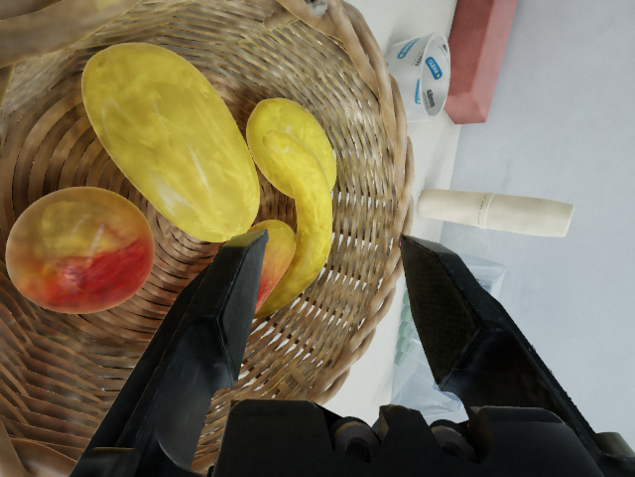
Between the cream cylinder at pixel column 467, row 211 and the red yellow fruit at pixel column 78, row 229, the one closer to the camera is the red yellow fruit.
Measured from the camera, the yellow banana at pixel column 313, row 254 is 17.9 cm away.
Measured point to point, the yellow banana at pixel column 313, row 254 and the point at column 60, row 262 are 12.6 cm apart.
